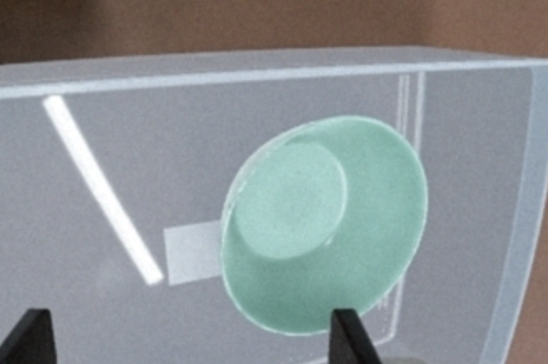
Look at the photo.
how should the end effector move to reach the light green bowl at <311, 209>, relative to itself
6.2 centimetres to the right / 0.2 centimetres up / 13.7 centimetres forward.
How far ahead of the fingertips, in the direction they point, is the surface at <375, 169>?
Around 12.6 centimetres.
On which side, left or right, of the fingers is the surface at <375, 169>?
Right.
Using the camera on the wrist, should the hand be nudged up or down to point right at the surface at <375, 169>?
Up.
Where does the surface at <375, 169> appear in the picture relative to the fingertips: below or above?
Above.
